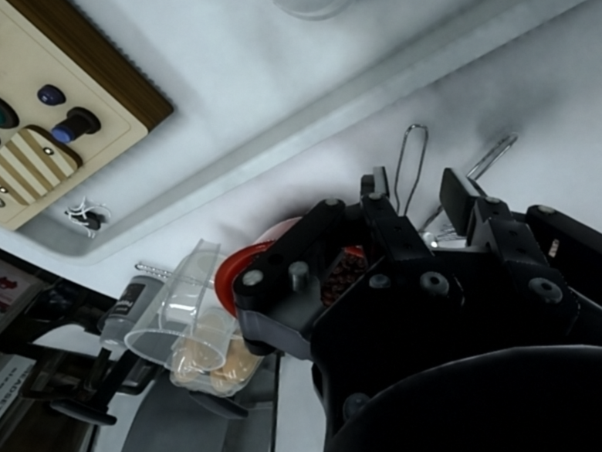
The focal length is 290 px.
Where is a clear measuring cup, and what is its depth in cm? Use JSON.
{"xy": [175, 329], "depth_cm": 22.1}
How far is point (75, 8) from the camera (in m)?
0.15
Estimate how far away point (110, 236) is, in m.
0.25
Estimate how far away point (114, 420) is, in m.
1.10
